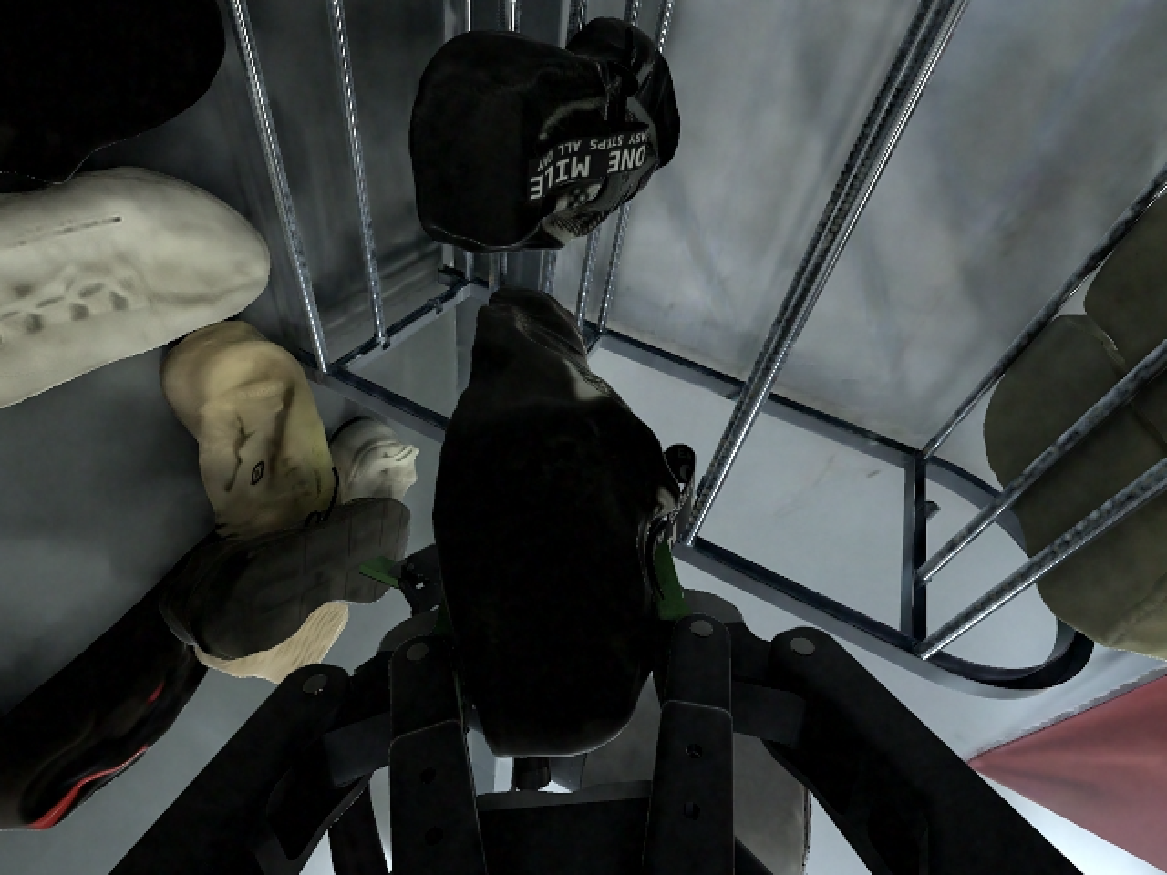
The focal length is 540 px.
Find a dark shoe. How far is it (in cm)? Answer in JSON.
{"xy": [236, 587], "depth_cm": 37.6}
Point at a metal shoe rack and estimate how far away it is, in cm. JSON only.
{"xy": [1007, 684], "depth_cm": 34.7}
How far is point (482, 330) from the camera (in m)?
0.191
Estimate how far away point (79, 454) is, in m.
0.329
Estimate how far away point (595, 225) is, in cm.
27.1
